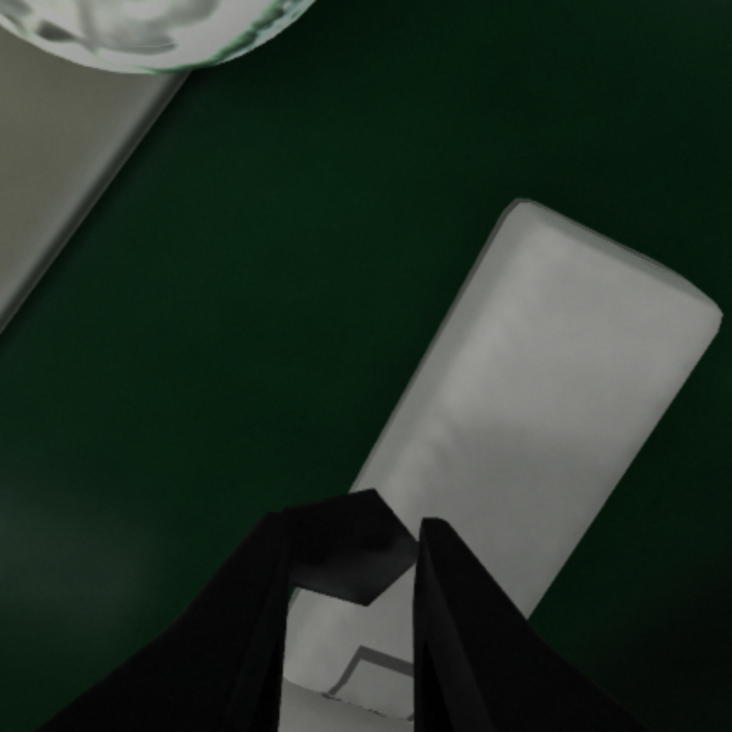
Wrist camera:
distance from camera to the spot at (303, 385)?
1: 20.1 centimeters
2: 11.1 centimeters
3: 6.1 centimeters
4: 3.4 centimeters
1
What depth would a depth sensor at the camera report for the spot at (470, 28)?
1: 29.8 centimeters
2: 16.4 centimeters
2
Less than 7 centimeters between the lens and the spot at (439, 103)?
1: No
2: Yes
1
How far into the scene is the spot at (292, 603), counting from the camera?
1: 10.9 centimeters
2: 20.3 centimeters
2
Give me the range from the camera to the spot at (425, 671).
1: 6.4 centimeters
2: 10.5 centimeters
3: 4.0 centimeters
2
